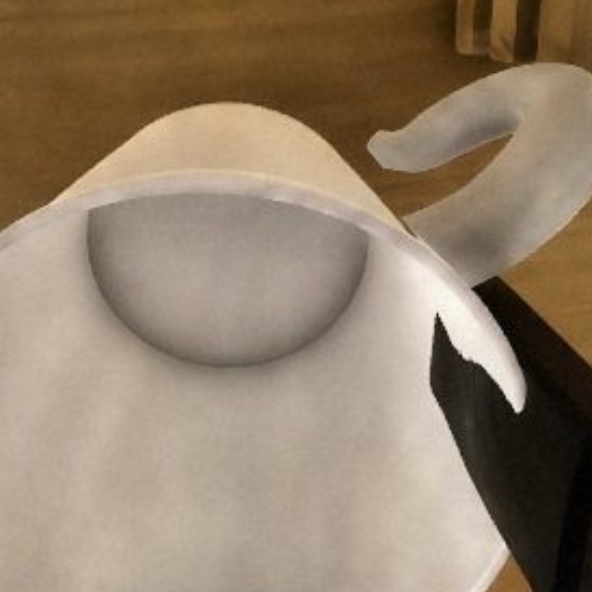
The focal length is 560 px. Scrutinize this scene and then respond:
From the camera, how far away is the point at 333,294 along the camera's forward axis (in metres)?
0.14

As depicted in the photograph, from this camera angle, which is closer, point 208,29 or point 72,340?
point 72,340

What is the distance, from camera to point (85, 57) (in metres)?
0.15

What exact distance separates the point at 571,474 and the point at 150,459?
0.08 m

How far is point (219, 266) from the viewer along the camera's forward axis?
0.433 ft

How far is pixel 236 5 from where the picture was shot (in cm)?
14.4

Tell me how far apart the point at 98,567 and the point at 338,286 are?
75mm

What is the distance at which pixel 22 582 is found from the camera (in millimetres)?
81

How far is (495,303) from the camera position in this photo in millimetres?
76

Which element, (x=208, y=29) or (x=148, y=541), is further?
(x=208, y=29)

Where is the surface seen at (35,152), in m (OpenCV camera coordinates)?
(-0.079, -0.044, 0.158)

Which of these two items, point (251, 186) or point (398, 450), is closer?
point (251, 186)

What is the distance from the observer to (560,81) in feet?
0.23

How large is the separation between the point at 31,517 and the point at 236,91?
116mm

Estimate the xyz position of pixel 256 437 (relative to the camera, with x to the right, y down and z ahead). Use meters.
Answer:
(-0.009, 0.028, 0.124)

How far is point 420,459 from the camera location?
0.312 feet

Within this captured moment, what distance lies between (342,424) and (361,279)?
0.04m
